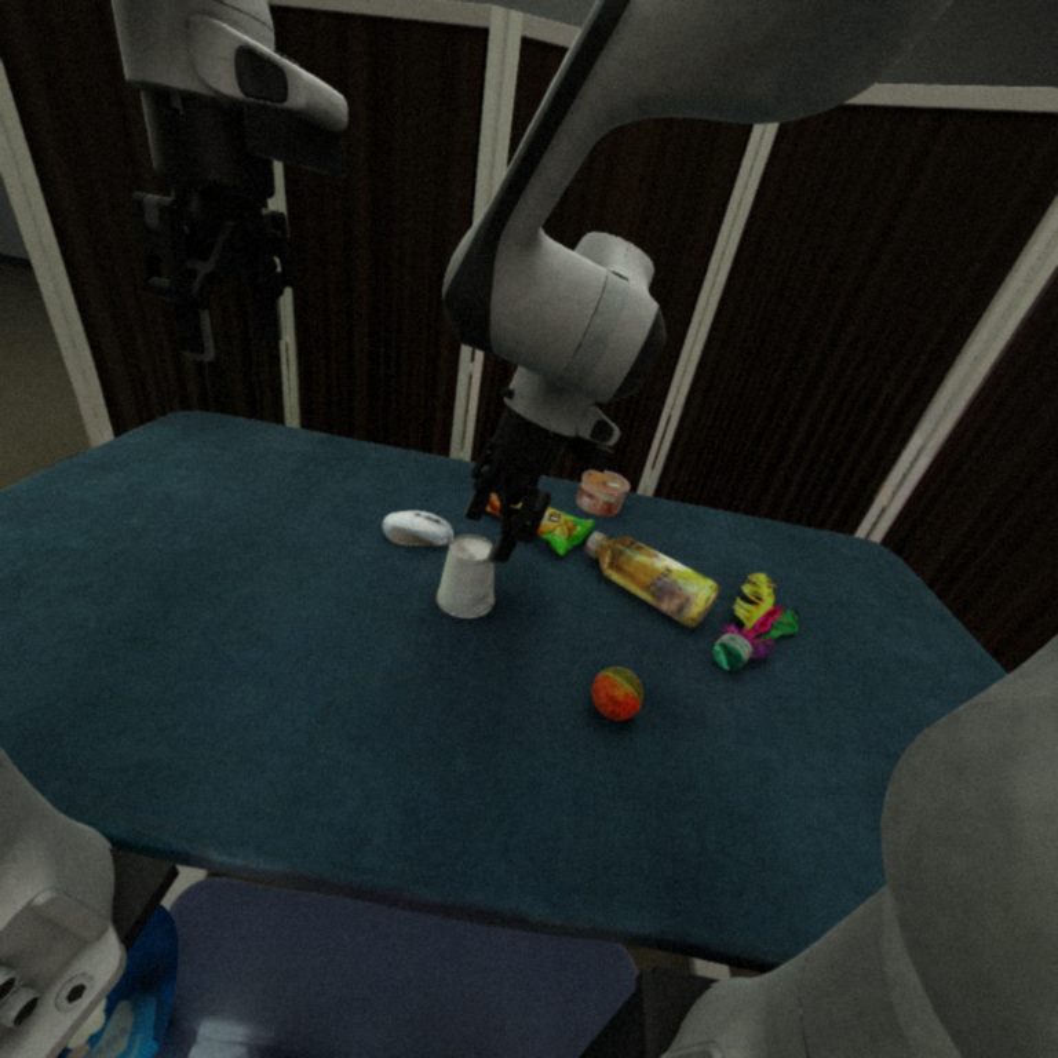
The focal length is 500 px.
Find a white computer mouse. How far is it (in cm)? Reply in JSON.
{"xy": [409, 522], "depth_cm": 70.5}
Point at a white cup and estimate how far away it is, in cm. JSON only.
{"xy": [463, 558], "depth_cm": 57.6}
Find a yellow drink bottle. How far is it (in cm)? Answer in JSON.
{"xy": [617, 555], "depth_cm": 69.2}
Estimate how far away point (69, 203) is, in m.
1.07
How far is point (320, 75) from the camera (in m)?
1.05
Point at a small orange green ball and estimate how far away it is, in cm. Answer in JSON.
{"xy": [623, 695], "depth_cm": 49.2}
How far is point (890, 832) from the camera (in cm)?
11.4
